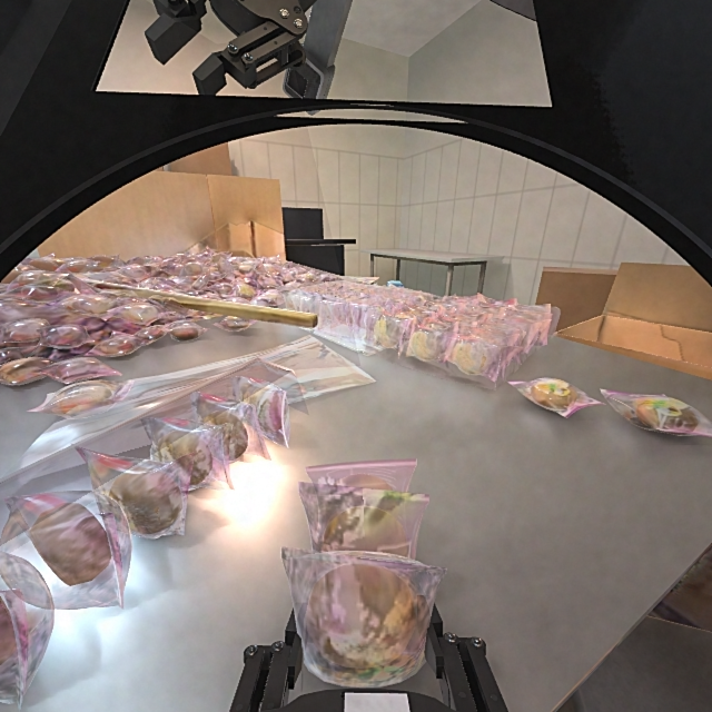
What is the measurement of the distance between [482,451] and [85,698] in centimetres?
32.9

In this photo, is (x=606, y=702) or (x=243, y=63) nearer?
(x=243, y=63)

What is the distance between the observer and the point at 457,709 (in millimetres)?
99

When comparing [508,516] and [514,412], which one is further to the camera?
[514,412]

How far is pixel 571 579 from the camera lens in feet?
0.68

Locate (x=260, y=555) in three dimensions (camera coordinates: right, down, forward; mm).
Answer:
(-68, 144, 223)

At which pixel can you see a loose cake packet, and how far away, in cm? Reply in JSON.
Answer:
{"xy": [644, 407], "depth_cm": 36.3}

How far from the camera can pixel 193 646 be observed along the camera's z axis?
174 millimetres

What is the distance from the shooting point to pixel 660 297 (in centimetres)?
85.8

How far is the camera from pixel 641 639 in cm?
46.4

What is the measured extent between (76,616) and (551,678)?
0.27 meters

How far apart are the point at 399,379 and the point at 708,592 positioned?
804mm

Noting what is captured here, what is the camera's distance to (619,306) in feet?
3.04

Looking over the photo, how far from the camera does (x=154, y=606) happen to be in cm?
19.2

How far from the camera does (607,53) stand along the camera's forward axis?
0.60 inches

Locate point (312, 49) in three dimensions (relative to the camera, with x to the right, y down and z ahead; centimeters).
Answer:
(-4.4, -30.7, 31.1)

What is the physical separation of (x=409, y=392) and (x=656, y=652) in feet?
1.70

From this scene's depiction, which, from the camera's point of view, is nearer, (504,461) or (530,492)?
(530,492)
